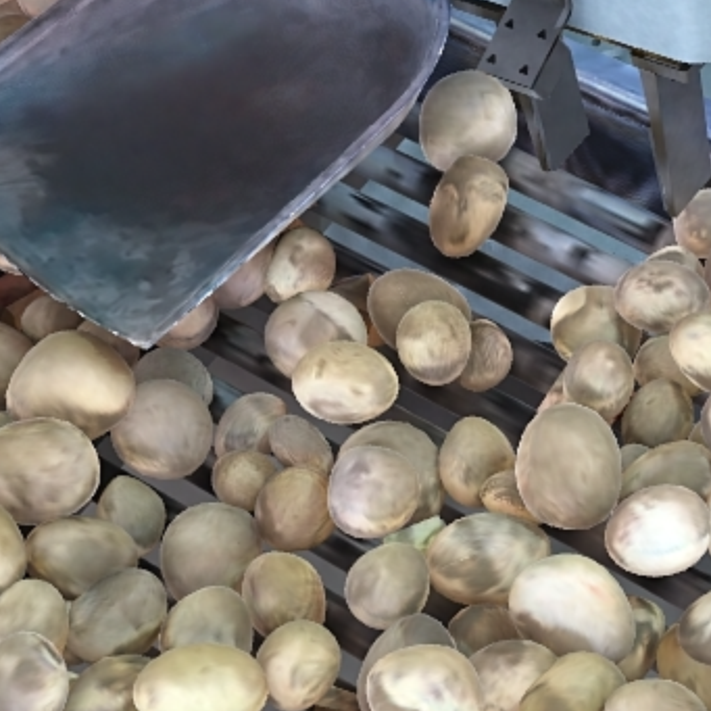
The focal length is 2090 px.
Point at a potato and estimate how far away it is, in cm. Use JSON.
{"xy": [678, 288], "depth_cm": 94.7}
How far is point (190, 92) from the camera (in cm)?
102.9
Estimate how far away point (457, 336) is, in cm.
93.3
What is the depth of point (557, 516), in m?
0.873
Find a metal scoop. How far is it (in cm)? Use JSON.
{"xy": [149, 163], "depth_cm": 99.6}
